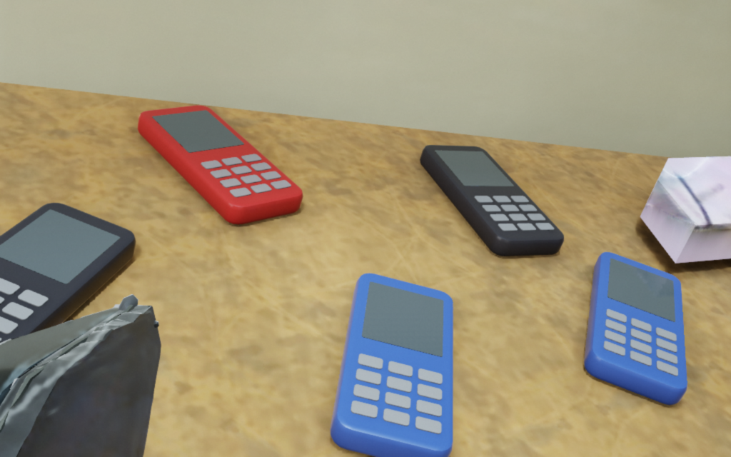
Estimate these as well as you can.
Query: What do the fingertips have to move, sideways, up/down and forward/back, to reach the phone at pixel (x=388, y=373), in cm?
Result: Left 1.7 centimeters, down 17.2 centimeters and forward 20.9 centimeters.
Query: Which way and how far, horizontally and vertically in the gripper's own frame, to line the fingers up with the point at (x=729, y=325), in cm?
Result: Right 17.7 centimeters and down 22.9 centimeters.
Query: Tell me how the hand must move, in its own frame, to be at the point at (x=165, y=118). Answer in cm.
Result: Left 15.8 centimeters, down 12.8 centimeters and forward 38.6 centimeters.
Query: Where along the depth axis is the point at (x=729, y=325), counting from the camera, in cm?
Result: 50.0 centimeters.
